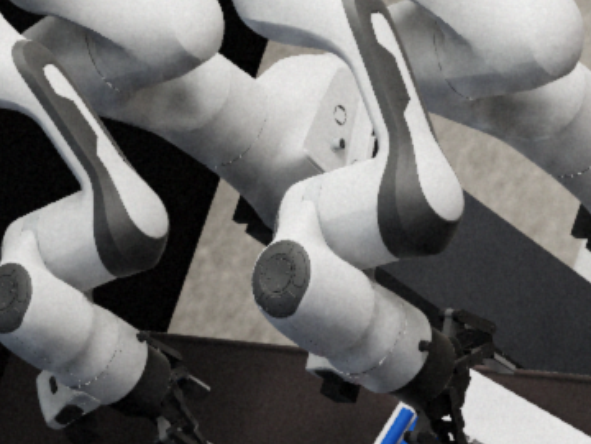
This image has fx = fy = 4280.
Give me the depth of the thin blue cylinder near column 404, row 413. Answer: about 4.57 m
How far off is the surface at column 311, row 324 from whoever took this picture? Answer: about 3.87 m
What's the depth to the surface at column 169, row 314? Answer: about 6.04 m
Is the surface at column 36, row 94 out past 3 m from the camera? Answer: yes
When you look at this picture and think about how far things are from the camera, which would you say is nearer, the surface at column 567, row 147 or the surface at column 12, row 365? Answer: the surface at column 567, row 147
